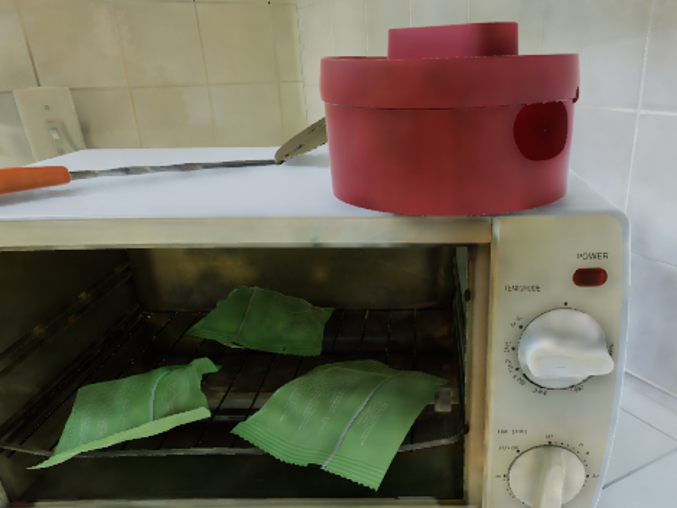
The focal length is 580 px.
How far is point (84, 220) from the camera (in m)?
0.254
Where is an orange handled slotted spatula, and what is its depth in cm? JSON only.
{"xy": [19, 179], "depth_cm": 28.3}
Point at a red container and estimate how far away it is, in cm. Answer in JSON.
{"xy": [400, 133], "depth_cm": 23.3}
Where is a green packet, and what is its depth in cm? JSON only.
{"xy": [348, 433], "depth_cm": 30.5}
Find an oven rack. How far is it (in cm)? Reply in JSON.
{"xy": [38, 450], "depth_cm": 31.3}
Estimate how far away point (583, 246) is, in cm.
25.3
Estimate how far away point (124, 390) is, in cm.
33.6
